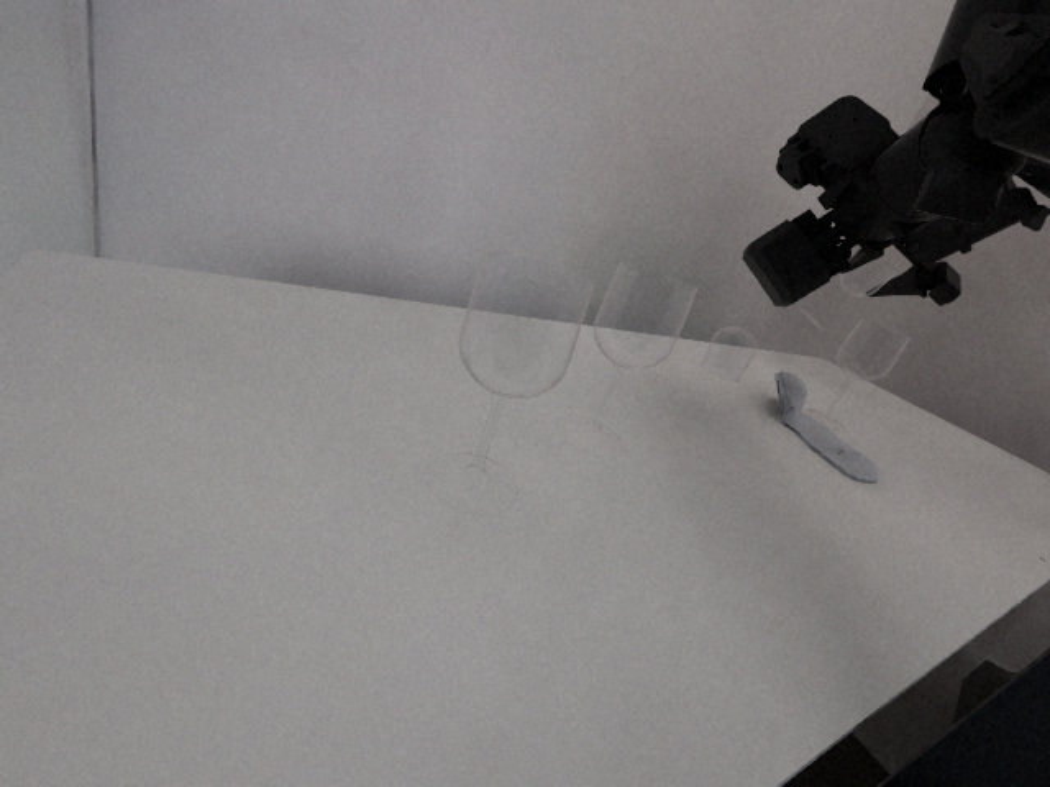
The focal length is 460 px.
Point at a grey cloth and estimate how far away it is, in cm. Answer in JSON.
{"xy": [821, 438], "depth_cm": 51.4}
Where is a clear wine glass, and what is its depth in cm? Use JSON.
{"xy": [857, 277], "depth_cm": 73.7}
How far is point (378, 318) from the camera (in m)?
0.449
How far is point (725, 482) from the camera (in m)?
0.369
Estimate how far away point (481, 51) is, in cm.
58.9
